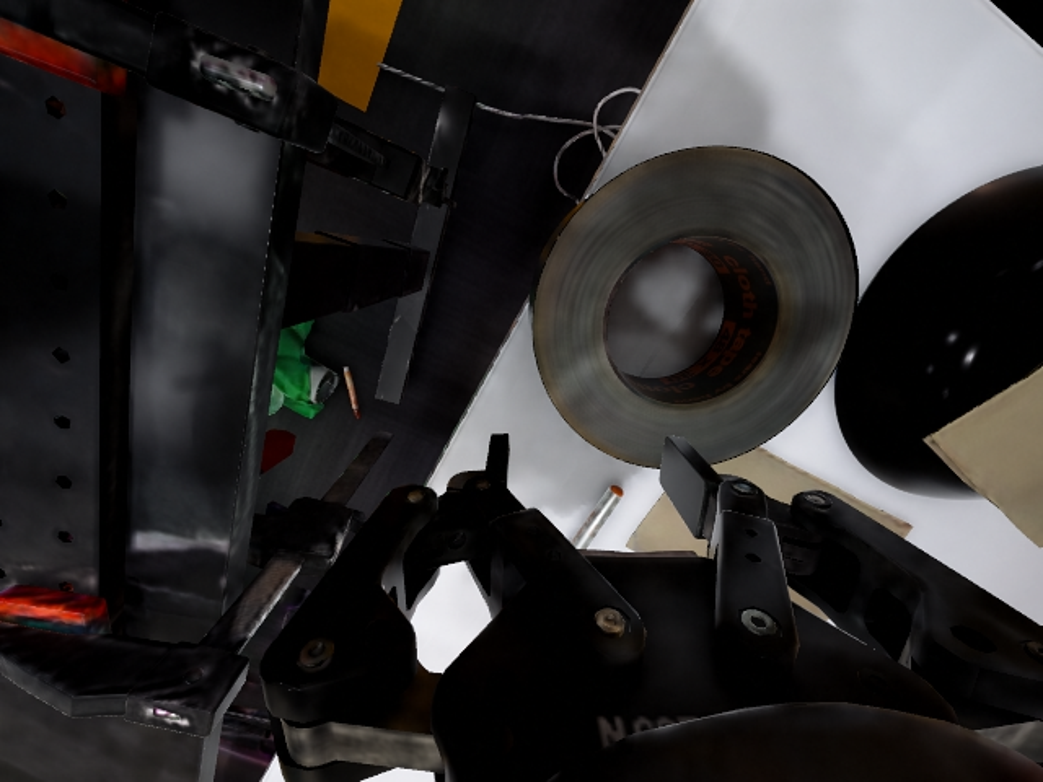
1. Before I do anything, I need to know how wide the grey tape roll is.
14.7 cm
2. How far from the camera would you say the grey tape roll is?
16.9 cm
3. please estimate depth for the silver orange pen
25.7 cm
